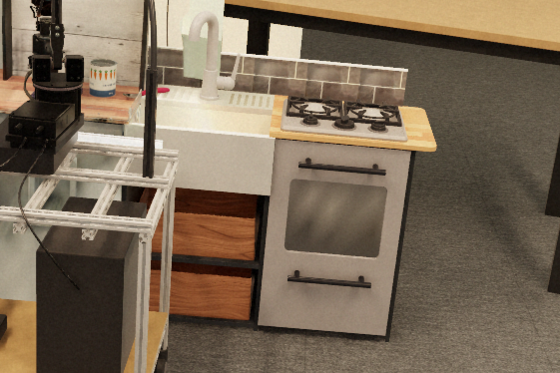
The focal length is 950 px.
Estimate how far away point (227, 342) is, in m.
2.279
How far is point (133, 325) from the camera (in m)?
1.901
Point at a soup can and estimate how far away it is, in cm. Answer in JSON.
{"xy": [108, 81], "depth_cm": 225.5}
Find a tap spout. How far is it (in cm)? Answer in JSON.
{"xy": [196, 34], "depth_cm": 220.5}
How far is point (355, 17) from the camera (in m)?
2.518
